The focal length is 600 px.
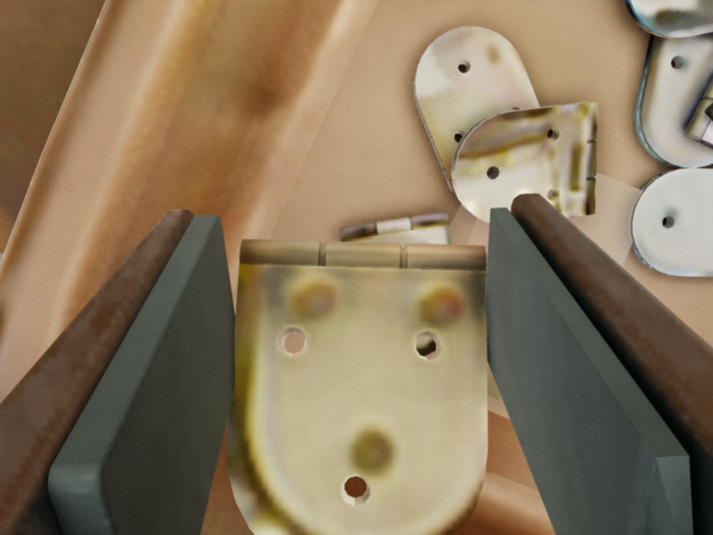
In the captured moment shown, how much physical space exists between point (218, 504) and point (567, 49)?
162 millimetres

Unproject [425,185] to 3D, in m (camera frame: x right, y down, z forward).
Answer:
(0.021, -0.025, 0.186)

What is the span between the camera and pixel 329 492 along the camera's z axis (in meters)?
0.075

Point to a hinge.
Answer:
[331, 390]

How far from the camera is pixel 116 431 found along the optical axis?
3.8cm

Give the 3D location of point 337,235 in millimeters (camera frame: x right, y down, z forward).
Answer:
(-6, -10, 187)

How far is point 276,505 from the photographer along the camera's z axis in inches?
2.92

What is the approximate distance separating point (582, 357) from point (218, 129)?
120 millimetres

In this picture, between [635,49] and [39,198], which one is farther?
[635,49]

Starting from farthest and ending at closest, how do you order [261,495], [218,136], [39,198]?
[218,136] > [39,198] > [261,495]

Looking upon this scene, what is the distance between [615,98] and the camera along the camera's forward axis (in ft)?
0.601

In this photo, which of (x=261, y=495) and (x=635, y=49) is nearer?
(x=261, y=495)

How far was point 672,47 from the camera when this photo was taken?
0.175m

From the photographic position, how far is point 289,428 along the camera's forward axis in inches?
2.99

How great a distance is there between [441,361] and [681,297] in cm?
14.8

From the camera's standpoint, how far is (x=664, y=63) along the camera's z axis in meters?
0.176

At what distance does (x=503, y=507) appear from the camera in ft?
0.655

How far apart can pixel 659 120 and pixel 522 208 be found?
0.438 feet
